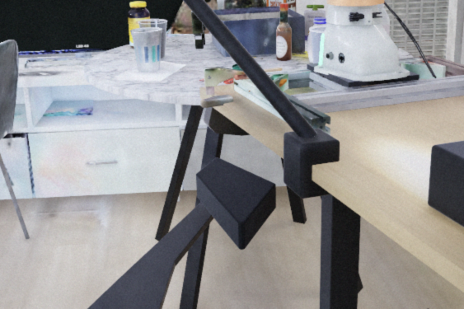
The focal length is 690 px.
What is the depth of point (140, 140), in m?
2.792
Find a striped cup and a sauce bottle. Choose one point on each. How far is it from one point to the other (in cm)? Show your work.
Striped cup: pixel (150, 62), depth ≈ 203.3 cm
Sauce bottle: pixel (283, 49), depth ≈ 215.6 cm
Offset across the image ≈ 40.8 cm
Depth offset = 215.6 − 203.3 = 12.3 cm
Distance = √(offset across the image² + depth offset²) = √(40.8² + 12.3²) = 42.6 cm
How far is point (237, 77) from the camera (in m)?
1.546
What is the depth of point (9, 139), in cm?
275.3
